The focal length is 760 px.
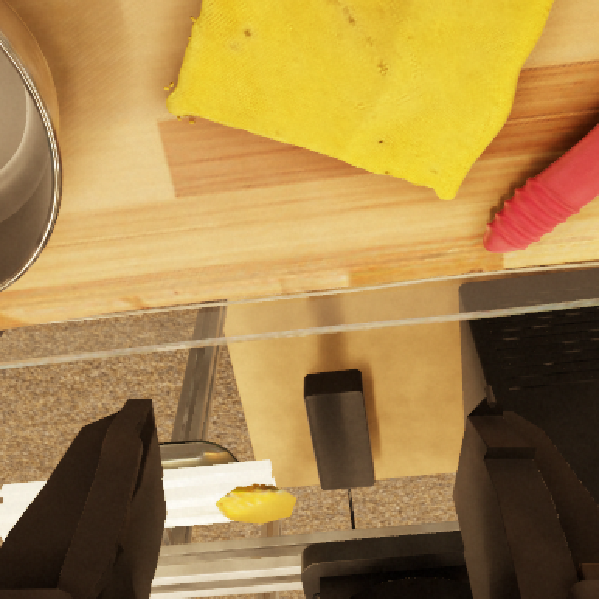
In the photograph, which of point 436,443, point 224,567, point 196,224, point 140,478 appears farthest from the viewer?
point 436,443

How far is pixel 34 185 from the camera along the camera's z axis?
25.7cm

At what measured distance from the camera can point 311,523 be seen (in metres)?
1.177

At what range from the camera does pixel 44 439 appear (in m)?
1.082

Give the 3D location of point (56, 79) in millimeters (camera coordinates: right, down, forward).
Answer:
(-80, -72, 248)

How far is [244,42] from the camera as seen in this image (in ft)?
0.754

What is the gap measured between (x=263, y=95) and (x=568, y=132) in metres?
0.104

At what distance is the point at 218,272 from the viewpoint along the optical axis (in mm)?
290

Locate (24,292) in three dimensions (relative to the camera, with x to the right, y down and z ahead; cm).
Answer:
(-10.7, -0.3, 29.6)

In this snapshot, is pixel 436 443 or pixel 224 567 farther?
pixel 436 443

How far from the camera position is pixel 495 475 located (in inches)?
4.27

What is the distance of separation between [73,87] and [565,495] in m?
0.204

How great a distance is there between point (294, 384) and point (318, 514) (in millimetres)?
442

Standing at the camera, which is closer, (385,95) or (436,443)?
(385,95)

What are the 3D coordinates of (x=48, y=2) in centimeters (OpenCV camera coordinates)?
(-7.8, -9.3, 23.4)

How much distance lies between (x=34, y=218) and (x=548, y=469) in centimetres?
18.3

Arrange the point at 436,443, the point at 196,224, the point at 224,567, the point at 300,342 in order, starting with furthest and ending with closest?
the point at 436,443 → the point at 300,342 → the point at 224,567 → the point at 196,224

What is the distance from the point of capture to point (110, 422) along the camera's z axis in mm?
121

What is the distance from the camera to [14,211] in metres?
0.260

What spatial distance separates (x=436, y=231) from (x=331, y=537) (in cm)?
19.3

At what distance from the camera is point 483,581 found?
113 millimetres

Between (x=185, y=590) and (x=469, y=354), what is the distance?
0.373 metres
